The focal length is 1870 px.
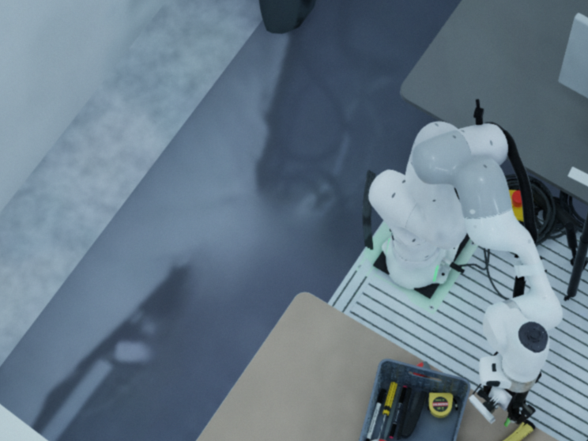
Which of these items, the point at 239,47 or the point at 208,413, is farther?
the point at 239,47

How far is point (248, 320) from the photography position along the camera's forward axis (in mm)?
5543

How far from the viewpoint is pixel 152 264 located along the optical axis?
561.8 centimetres

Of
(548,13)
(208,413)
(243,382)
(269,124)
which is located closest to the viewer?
(243,382)

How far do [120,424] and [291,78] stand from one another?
1237mm

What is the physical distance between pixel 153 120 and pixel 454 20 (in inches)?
48.15

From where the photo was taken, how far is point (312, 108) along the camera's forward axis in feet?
19.116

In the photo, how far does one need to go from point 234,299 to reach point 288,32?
92.5 cm

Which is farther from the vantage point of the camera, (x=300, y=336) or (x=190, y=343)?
(x=190, y=343)

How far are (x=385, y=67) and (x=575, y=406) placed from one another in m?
1.623

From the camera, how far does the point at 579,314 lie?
472.7 cm

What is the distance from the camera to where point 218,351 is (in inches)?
216.72

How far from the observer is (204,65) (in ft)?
19.320

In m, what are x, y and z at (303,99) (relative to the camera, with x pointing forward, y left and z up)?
(5.840, -0.031, 0.380)

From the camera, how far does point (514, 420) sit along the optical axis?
170.13 inches

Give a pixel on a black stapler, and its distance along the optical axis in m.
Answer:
(408,423), 4.449 m

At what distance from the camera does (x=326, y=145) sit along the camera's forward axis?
5.775 meters

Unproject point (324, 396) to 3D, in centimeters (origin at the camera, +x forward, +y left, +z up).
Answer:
(451.2, -7.4, -42.5)
